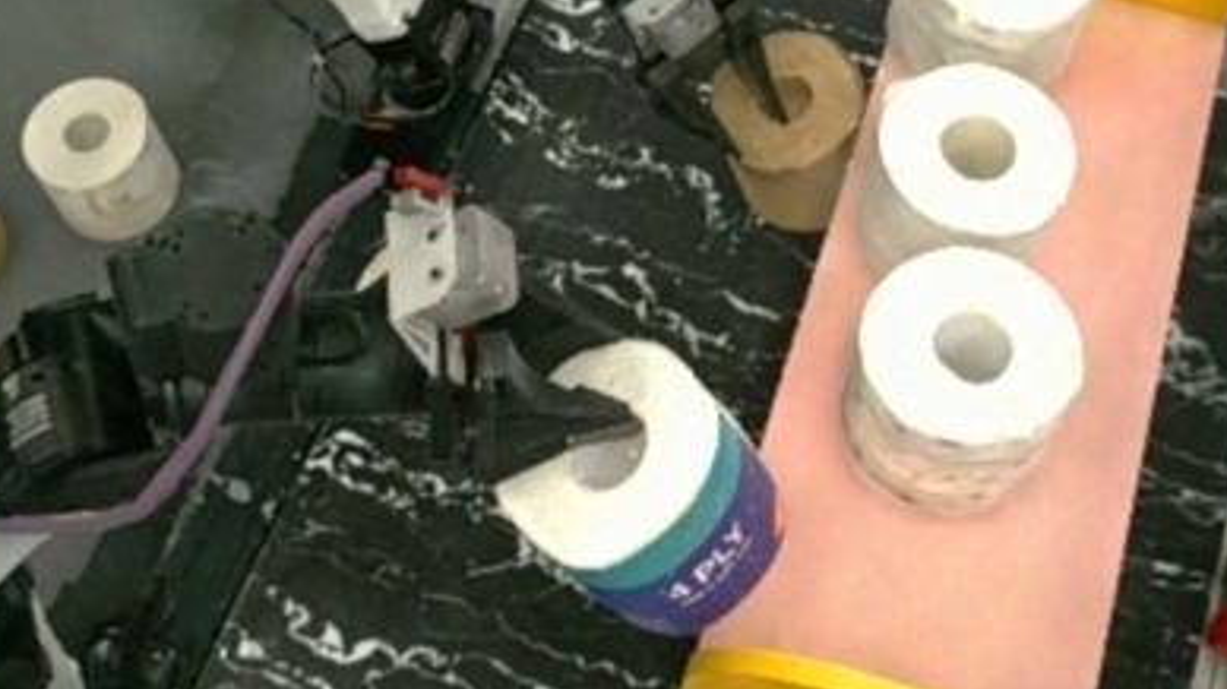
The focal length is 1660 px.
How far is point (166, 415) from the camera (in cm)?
69.8
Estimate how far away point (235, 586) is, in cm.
129.5
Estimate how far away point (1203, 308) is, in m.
1.395
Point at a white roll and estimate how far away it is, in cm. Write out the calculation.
Pixel: (99, 146)
Opposite edges: (56, 90), (148, 227)
Apparent size = √((148 - 56)² + (227 - 90)²) = 165 px
Physical size ≈ 13.9 cm
Distance = focal length · physical size / apparent size = 1660 · 13.9 / 165 = 139.8 cm
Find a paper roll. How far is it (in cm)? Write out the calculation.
Pixel: (656, 478)
Opposite edges: (564, 571), (725, 411)
Apparent size = √((725 - 564)² + (571 - 411)²) = 227 px
Physical size ≈ 10.3 cm
Distance = focal length · physical size / apparent size = 1660 · 10.3 / 227 = 75.3 cm
